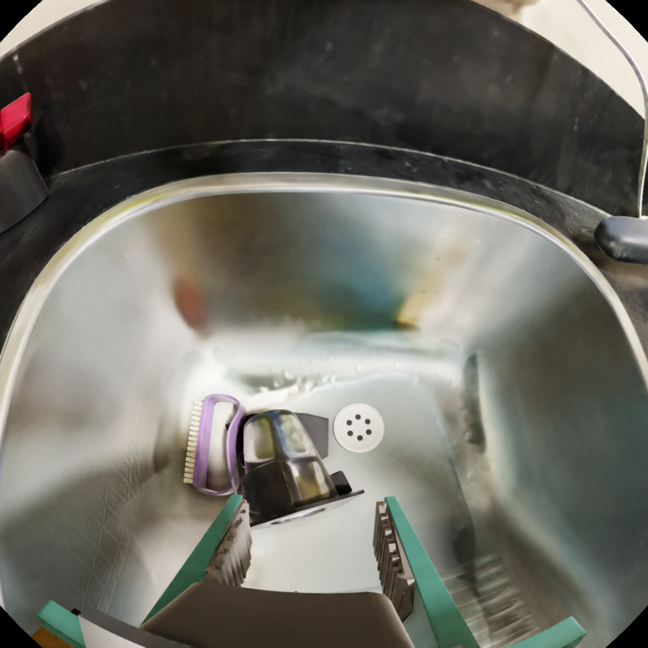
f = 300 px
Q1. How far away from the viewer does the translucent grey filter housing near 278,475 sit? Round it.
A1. approximately 19 centimetres

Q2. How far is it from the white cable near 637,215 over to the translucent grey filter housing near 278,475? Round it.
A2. approximately 40 centimetres

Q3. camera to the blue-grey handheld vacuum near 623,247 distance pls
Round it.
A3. approximately 15 centimetres

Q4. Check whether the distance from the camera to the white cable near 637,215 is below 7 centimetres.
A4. no

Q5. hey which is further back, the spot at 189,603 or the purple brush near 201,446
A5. the purple brush near 201,446

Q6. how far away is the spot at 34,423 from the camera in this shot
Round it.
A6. approximately 10 centimetres

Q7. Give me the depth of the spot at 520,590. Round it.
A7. approximately 14 centimetres

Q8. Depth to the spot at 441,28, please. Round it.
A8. approximately 12 centimetres

